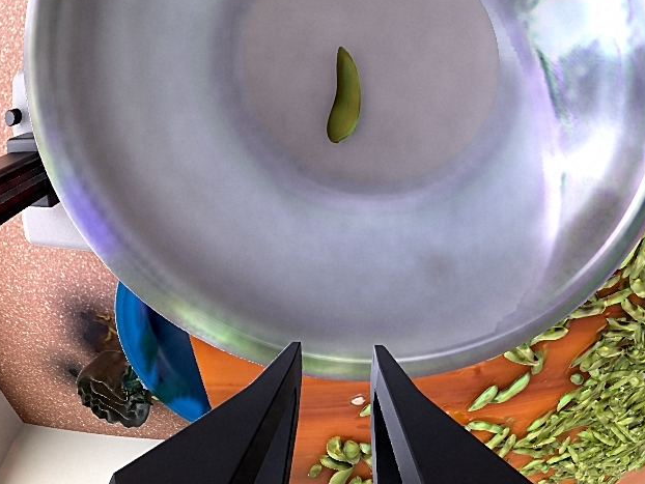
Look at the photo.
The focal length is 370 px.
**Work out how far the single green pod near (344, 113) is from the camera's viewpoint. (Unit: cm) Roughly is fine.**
16 cm

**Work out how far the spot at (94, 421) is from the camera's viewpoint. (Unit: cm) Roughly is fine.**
134 cm

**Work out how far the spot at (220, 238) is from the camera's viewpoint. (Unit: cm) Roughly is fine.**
15 cm

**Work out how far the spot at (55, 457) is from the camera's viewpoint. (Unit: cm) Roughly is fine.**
121 cm

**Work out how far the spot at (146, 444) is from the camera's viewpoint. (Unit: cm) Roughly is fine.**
137 cm

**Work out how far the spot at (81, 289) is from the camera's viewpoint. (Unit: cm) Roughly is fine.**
105 cm

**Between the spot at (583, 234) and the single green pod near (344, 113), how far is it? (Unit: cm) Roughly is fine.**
12 cm

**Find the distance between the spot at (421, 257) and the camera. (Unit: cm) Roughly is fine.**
17 cm

